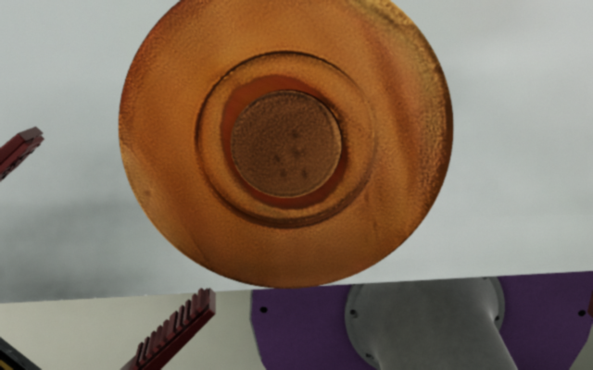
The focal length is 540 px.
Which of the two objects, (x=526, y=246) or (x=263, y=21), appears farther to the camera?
(x=526, y=246)

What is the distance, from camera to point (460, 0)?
0.28 metres

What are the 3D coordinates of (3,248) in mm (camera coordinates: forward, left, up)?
(333, 180, -39)

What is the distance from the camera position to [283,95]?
125 mm

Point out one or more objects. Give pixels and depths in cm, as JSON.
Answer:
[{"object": "brown wooden lid", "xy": [252, 177], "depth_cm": 13.1}]

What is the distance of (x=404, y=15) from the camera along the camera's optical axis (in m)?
0.12

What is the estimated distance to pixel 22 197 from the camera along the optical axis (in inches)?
12.65

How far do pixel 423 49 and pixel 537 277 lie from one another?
2.710 ft

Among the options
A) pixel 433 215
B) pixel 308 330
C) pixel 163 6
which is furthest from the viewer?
pixel 308 330

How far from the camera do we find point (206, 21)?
0.12 metres

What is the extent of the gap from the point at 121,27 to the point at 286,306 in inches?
25.47

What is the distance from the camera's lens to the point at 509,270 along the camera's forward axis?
0.34 meters

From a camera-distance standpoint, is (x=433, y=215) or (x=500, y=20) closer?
(x=500, y=20)

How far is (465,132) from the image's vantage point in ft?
1.01

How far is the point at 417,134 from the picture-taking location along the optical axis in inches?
5.07

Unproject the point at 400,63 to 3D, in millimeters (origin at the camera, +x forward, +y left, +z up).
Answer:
(123, -24, 28)

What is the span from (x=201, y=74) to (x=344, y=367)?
0.86 metres

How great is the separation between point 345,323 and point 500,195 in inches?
23.55
